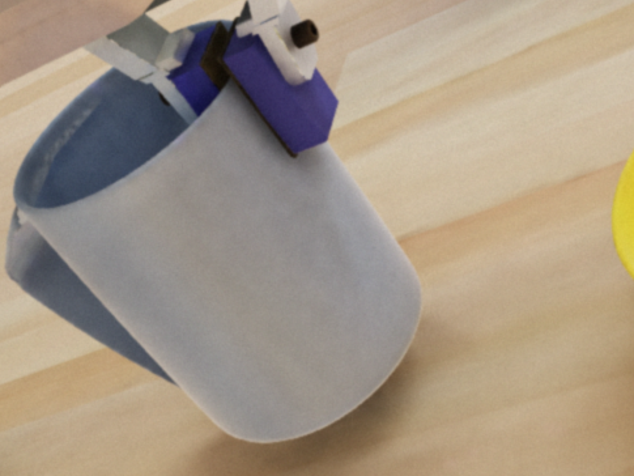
> Distance of the surface at 245,77 relative to the blue-grey container at pixel 139,188?
Options: 0.04 m | 0.02 m
0.04 m
> Does the blue-grey container at pixel 139,188 or the surface at 400,293 sit farther from the camera?
Options: the surface at 400,293 | the blue-grey container at pixel 139,188
the surface at 400,293
> So how far away from us is the surface at 245,77 in this picture?
Options: 0.47 m | 0.97 m | 0.33 m | 0.68 m
0.33 m
> What's the spatial distance between the surface at 264,224 and the surface at 127,306?
Options: 0.05 m | 0.03 m
0.05 m
> how far away is the surface at 164,339 from the camera in this shot
Options: 0.36 m | 0.79 m | 0.16 m
0.36 m
> What distance separates the surface at 98,135 from the camera?
Options: 0.06 m | 0.39 m | 0.21 m | 0.12 m
0.39 m
> Range to the surface at 264,224?
Options: 0.52 m | 0.34 m
0.34 m
